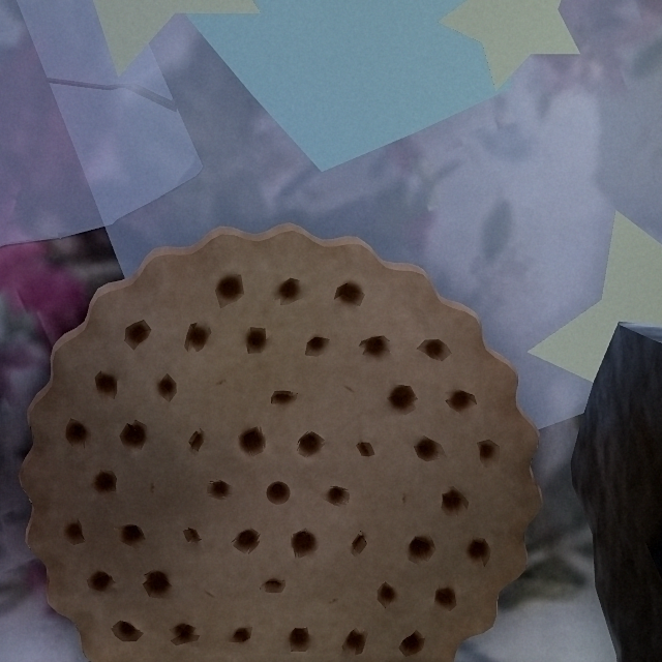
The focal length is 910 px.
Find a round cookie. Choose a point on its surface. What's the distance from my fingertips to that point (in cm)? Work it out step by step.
Where the fingertips would meet: pixel (288, 397), depth ≈ 7.8 cm
Round cookie: pixel (388, 471), depth ≈ 8.1 cm
Forward = object depth − fingertip depth = 8.1 − 7.8 = 0.3 cm
Right of the fingertips ≈ 0.9 cm
Down from the fingertips ≈ 0.7 cm
Distance = √(forward² + right² + down²) = √(0.3² + 0.9² + 0.7²) = 1.2 cm
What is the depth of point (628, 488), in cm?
7.0
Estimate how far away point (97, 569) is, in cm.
8.3
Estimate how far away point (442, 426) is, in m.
0.080
